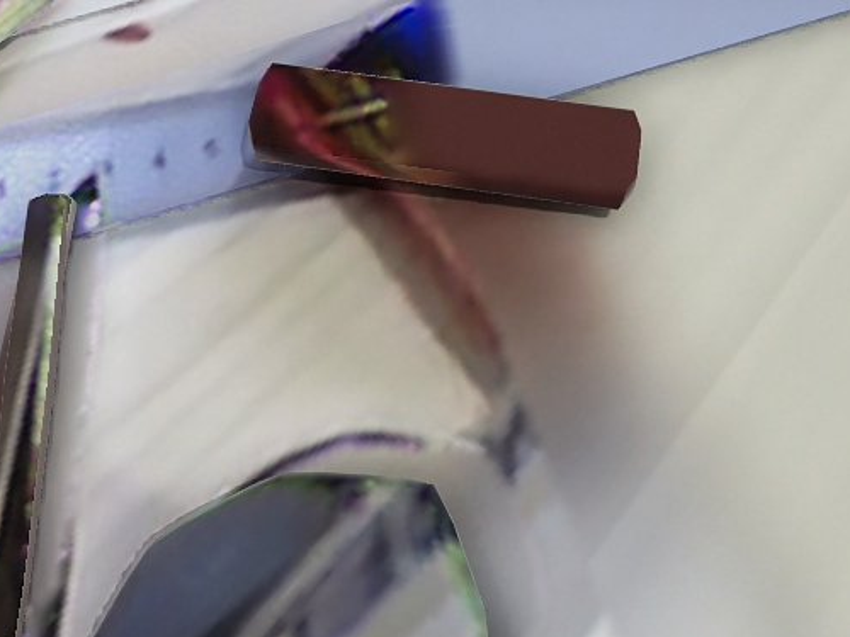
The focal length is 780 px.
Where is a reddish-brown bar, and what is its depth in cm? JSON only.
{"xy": [413, 148], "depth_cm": 13.8}
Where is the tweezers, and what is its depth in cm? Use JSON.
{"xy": [11, 481], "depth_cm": 12.5}
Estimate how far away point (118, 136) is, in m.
0.154
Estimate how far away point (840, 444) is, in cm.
12.9
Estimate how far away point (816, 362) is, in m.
0.134
